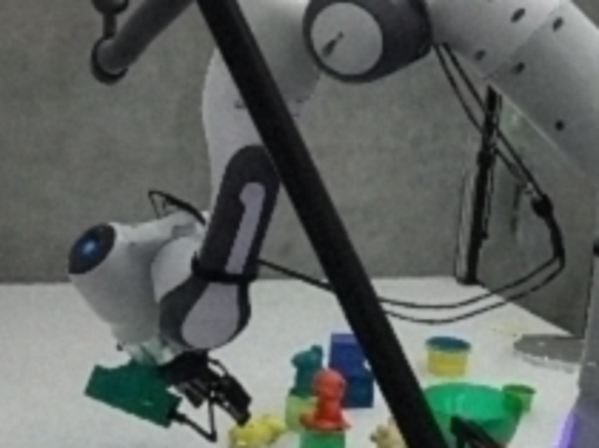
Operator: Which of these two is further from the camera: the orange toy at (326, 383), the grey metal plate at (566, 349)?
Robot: grey metal plate
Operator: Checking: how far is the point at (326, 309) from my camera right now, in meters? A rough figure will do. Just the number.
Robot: 2.4
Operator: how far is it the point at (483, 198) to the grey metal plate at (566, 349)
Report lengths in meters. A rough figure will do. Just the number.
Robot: 0.6
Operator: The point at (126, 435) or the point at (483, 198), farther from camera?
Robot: point at (483, 198)
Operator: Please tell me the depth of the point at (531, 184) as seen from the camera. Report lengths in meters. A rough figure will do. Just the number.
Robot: 1.1
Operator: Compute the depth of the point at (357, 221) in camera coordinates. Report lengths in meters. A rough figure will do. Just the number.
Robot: 2.7
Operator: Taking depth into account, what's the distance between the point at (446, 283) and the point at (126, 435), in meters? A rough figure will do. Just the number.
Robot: 1.2
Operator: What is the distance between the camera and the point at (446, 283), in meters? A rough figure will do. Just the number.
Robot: 2.7
